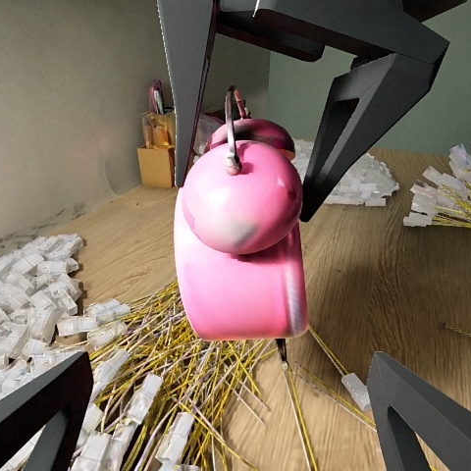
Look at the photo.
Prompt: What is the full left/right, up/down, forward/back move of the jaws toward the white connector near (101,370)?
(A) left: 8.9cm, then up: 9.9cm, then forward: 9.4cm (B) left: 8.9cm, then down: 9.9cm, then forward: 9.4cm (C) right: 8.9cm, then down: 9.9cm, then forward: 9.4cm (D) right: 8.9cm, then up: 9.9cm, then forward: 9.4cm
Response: B

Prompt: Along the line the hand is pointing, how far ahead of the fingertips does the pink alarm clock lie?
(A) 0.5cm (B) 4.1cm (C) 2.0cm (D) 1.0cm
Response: B

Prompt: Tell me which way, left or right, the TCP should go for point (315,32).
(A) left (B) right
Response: B

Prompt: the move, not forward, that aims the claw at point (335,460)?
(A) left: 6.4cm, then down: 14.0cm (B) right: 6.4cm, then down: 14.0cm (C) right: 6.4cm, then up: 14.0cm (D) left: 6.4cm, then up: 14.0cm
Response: B

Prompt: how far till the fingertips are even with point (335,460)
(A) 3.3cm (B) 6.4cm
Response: B

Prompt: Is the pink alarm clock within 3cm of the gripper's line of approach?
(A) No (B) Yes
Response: A

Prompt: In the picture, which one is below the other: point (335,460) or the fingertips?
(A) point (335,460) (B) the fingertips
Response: A

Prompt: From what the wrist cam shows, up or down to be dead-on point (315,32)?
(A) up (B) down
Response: A

